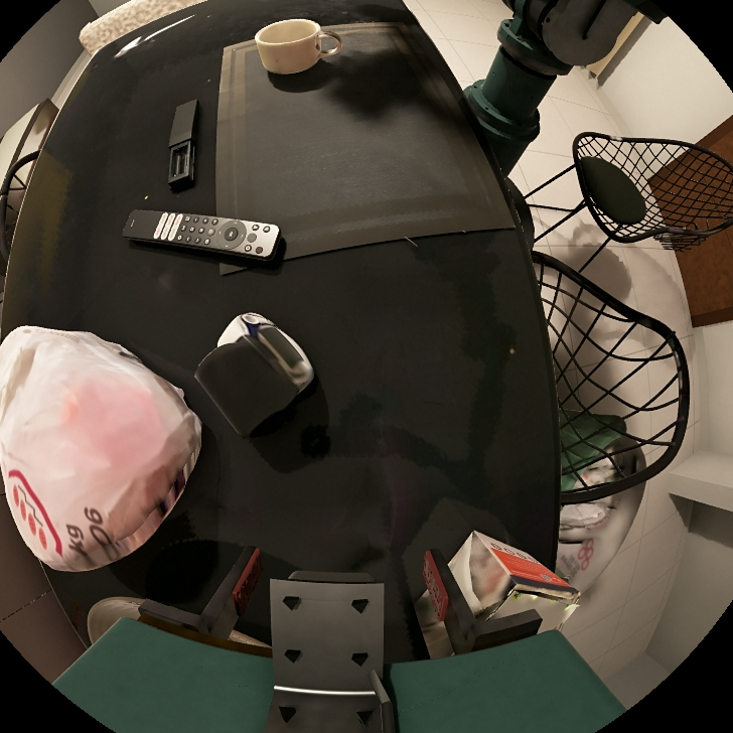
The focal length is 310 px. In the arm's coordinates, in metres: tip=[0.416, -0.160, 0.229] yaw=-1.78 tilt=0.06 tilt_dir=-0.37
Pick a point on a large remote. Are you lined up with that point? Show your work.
Large remote: at (173, 227)
Where the gripper would land: (346, 485)
Offset right in the picture ~ -0.186 m
Offset up in the picture ~ 0.254 m
Picture right, in the arm's axes = (cos(yaw), sin(yaw)) = (cos(-1.78), sin(-1.78)) = (-0.208, -0.978)
Picture up, in the arm's axes = (-sin(yaw), cos(yaw)) = (0.978, -0.208)
Move = offset right * picture right + offset up * picture up = -0.186 * (-0.208, -0.978) + 0.254 * (0.978, -0.208) = (0.287, 0.129) m
Goal = tip + move = (0.416, -0.160) + (0.287, 0.129) = (0.703, -0.031) m
Length of the move = sqrt(0.287**2 + 0.129**2) = 0.315 m
Lined up (within 0.02 m)? 0.315 >= 0.02, so no
